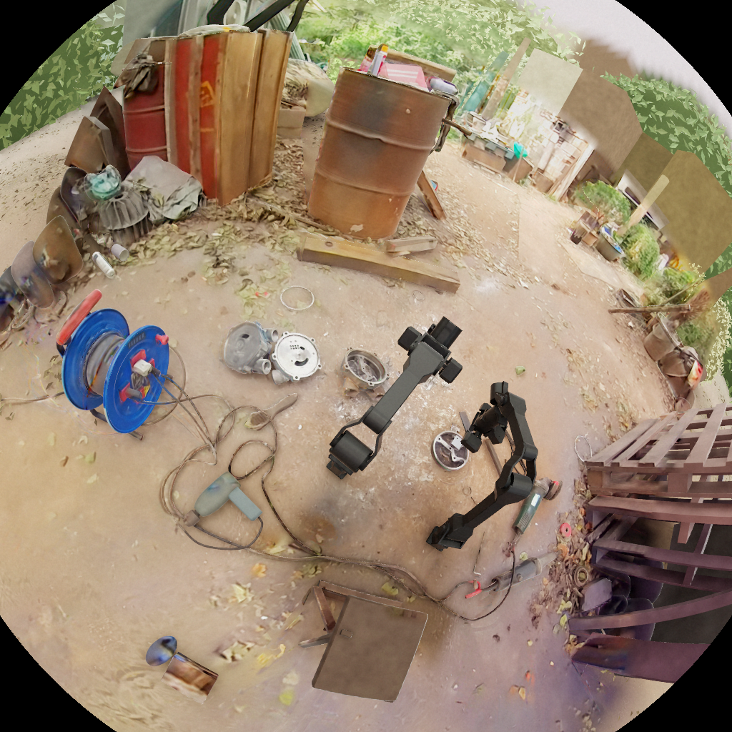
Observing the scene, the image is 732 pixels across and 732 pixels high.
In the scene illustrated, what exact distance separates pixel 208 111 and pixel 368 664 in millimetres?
2110

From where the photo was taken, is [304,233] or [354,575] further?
[304,233]

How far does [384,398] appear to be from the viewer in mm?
567

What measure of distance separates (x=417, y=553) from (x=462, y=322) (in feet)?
3.50

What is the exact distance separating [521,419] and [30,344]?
6.085ft

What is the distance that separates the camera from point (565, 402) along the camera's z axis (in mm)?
1375

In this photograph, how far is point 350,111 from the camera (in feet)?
3.42

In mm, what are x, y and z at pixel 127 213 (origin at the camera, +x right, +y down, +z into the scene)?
(-1157, -741, 1031)

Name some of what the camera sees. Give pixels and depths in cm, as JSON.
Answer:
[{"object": "electric drill", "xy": [221, 485], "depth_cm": 73.0}, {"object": "blue cable reel", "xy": [113, 362], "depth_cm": 53.0}, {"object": "small stool", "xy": [389, 646], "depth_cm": 41.0}, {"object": "thin cable", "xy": [473, 581], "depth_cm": 77.0}, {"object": "long wooden beam", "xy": [317, 253], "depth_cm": 133.8}, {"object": "thin brown cord", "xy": [299, 542], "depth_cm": 75.1}]

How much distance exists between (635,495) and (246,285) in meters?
2.30

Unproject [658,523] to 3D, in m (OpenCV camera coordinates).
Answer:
(1.817, 0.978, 1.080)

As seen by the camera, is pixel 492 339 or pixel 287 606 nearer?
pixel 287 606

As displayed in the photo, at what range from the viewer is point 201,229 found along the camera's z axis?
1341mm

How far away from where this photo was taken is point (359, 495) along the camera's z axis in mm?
884

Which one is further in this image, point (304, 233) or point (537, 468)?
point (304, 233)

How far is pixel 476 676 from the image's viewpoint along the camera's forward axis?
592 millimetres

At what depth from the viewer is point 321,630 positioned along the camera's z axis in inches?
24.58

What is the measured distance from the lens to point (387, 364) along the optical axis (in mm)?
1186
